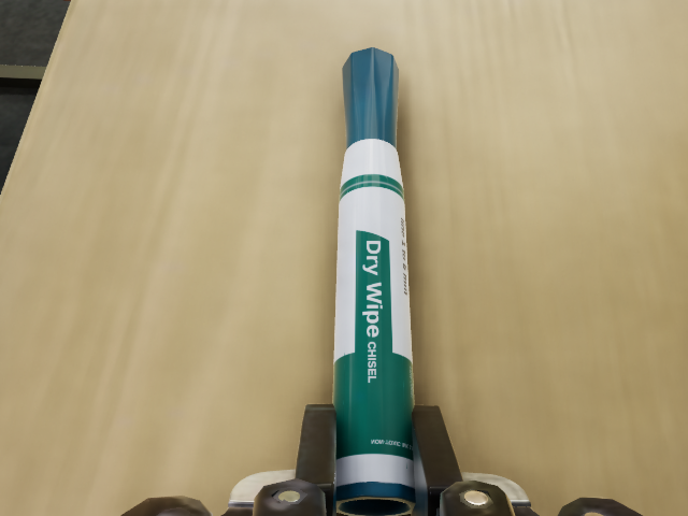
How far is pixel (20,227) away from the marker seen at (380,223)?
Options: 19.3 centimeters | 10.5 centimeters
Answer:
10.5 centimeters
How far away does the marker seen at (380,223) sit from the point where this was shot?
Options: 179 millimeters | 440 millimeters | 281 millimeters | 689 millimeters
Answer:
179 millimeters
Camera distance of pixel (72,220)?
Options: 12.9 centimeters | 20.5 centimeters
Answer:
20.5 centimeters
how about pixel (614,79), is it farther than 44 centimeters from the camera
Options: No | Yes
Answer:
No
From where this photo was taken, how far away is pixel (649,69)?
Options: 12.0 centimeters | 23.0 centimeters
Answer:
23.0 centimeters
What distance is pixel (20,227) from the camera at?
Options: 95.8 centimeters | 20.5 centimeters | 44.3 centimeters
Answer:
20.5 centimeters
